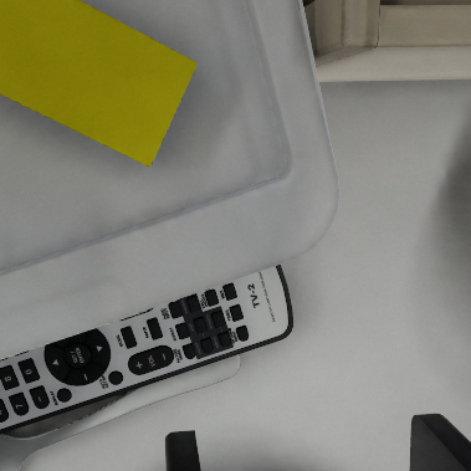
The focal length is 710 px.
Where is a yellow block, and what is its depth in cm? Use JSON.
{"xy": [66, 72], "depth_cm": 18.3}
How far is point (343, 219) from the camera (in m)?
0.345
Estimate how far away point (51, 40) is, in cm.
18.1
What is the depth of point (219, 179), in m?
0.214
